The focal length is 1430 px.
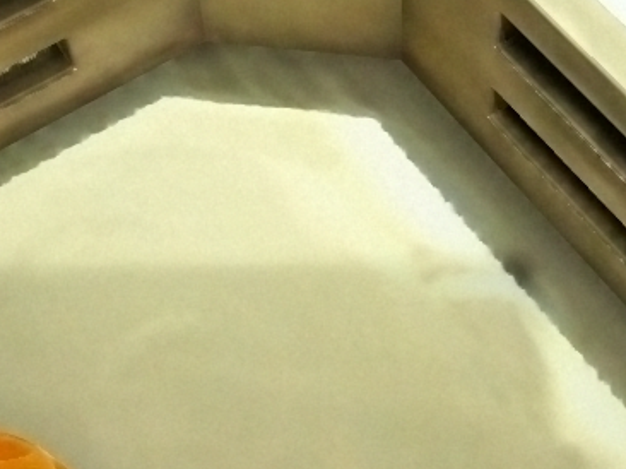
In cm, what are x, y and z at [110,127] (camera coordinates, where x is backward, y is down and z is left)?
(-27.7, -2.1, 4.0)

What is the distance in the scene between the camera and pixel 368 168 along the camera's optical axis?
0.270 meters

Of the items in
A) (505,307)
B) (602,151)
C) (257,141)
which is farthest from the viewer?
(257,141)

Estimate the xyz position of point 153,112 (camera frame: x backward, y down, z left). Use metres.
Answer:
(-0.279, -0.024, 0.031)

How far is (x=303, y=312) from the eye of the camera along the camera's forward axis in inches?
10.01

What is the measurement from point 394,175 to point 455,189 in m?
0.012

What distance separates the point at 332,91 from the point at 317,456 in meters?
0.076

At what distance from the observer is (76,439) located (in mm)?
244

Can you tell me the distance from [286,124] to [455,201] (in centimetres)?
3.7

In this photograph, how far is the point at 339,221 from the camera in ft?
0.865

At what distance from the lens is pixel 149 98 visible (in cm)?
28.1

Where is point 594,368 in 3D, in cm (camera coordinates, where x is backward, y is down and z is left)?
(-24.6, 2.3, -4.8)

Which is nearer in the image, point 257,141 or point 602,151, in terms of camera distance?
point 602,151

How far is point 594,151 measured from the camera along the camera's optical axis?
0.232m

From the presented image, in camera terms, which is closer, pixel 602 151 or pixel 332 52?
pixel 602 151

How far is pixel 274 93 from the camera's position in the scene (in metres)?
0.280

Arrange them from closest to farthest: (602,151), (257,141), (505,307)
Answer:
(602,151) → (505,307) → (257,141)

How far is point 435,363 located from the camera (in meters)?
0.248

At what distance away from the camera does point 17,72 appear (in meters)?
0.271

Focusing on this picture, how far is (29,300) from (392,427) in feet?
0.227

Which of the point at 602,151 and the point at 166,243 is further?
the point at 166,243

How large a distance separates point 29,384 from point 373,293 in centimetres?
6.2
